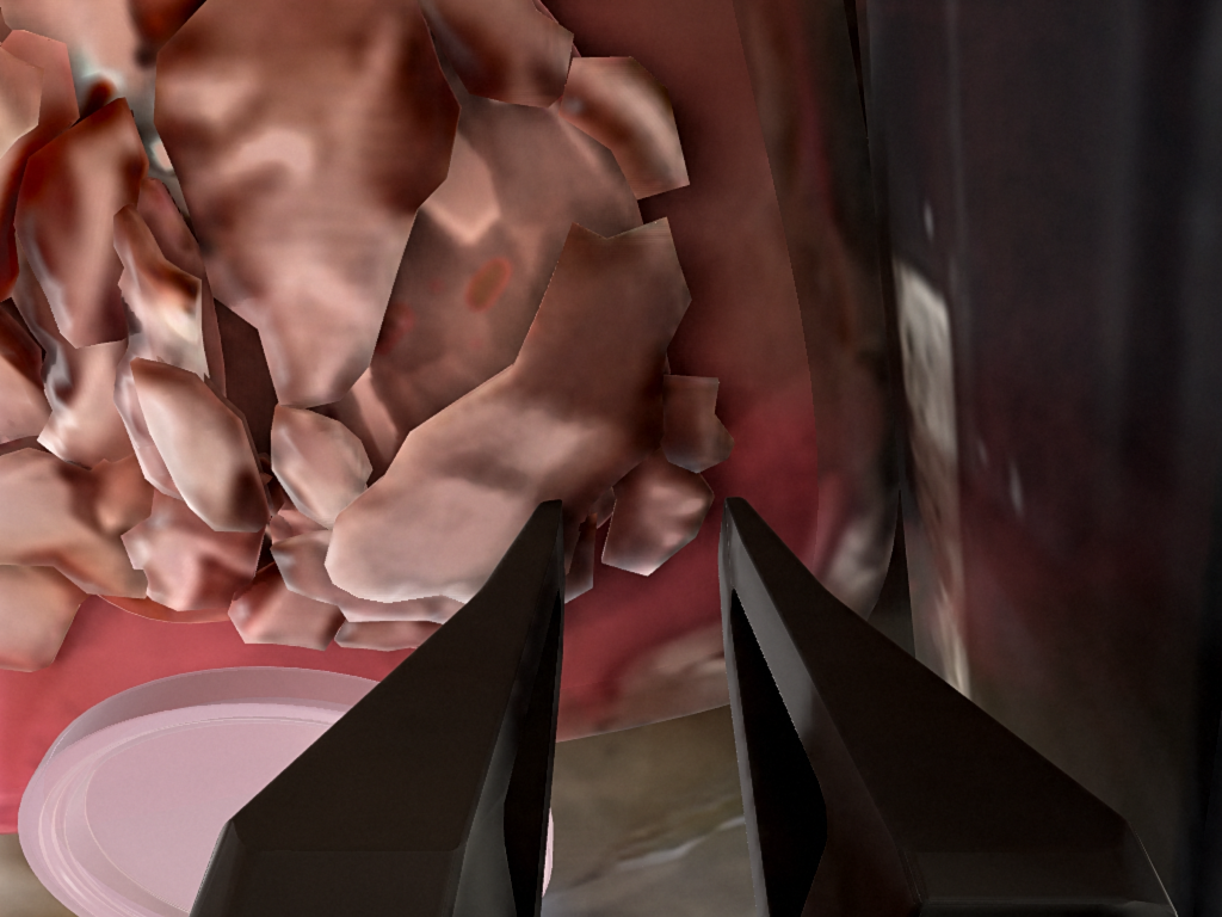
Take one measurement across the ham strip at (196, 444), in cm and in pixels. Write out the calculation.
Real size ≈ 1.4 cm
Endpoints: (164, 460), (245, 420)
Size in pixels = √((245 - 164)² + (460 - 420)²) = 90 px
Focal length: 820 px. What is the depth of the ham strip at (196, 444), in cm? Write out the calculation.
Depth = focal length · real size / size in pixels = 820 · 1.4 / 90 = 12.8 cm
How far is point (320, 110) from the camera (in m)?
0.103
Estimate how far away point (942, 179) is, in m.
0.091
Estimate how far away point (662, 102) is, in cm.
10.5
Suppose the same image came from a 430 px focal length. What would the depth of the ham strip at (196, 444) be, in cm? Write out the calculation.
Depth = focal length · real size / size in pixels = 430 · 1.4 / 90 = 6.7 cm
